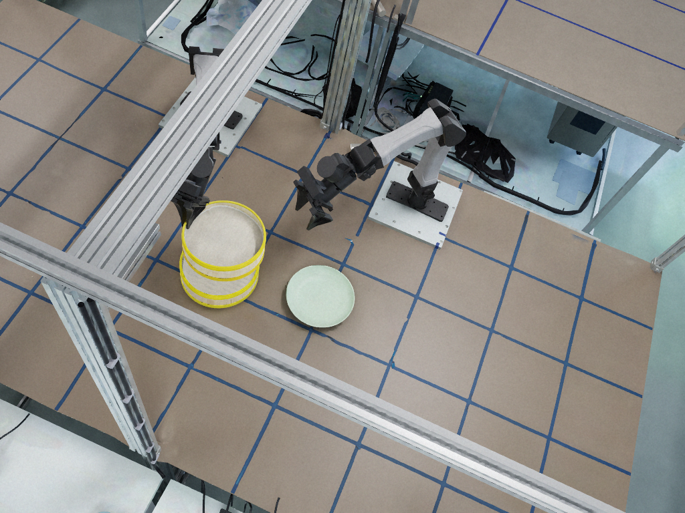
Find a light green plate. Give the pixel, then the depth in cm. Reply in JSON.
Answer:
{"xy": [307, 296], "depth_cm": 184.3}

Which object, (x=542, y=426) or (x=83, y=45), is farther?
(x=83, y=45)

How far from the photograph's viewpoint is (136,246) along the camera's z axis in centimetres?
86.7

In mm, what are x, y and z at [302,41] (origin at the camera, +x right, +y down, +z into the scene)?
(-214, -1139, 3367)

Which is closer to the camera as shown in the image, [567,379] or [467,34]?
[567,379]

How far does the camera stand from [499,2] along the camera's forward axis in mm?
2663

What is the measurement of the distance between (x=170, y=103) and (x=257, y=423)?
3.636 feet

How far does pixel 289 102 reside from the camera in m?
3.15

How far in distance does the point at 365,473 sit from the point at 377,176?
3.114 ft

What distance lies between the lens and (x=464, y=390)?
1.79 metres

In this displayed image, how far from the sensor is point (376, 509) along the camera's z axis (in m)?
1.59

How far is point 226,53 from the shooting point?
1.03m

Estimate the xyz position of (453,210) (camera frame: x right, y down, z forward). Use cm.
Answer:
(36.1, -14.9, 207.0)

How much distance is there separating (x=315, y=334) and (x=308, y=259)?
0.798 ft

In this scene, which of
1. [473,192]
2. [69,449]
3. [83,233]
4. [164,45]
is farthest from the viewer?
[164,45]

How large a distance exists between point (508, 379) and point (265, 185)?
943mm

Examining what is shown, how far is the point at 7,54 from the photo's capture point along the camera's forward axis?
210.7 centimetres

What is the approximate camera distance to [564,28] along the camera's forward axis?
264.8 centimetres
